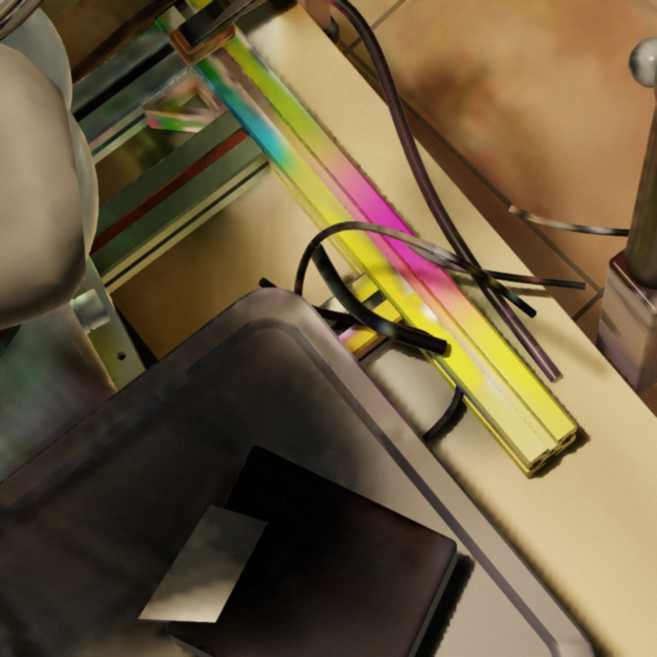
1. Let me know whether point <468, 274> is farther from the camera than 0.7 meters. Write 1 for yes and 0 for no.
1
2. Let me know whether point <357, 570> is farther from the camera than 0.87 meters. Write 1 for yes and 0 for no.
1
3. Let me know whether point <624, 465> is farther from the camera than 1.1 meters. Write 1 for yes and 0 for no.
1
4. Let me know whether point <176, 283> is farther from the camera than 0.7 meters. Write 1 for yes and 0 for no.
1
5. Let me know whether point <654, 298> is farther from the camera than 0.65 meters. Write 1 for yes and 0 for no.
1
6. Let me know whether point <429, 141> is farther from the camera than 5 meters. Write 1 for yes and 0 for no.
0
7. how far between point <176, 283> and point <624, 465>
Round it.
0.3 meters.
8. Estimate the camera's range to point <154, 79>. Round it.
1.6 meters.
